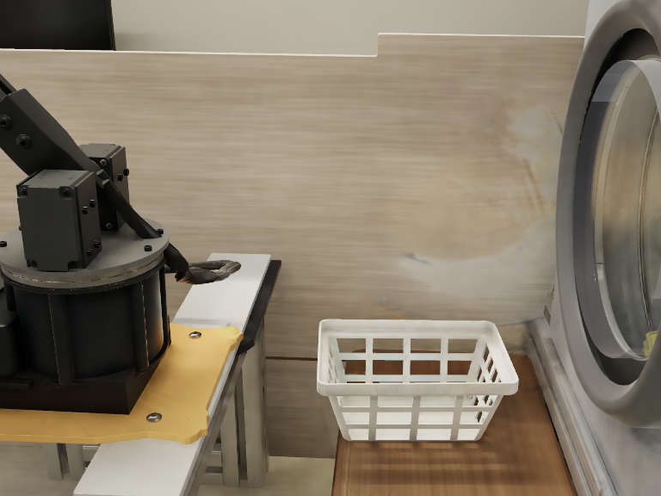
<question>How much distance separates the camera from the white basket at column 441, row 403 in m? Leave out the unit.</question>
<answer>0.631</answer>
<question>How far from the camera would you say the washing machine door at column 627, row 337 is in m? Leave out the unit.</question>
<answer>0.448</answer>
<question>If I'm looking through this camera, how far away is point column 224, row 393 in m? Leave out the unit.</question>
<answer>0.534</answer>
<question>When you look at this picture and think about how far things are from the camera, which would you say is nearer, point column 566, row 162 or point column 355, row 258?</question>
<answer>point column 566, row 162</answer>
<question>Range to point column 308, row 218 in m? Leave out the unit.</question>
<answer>0.680</answer>
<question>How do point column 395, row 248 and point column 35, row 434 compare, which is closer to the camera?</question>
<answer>point column 35, row 434</answer>
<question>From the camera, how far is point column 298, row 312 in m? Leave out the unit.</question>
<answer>0.716</answer>
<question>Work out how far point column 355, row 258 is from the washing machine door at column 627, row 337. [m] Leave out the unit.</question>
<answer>0.293</answer>
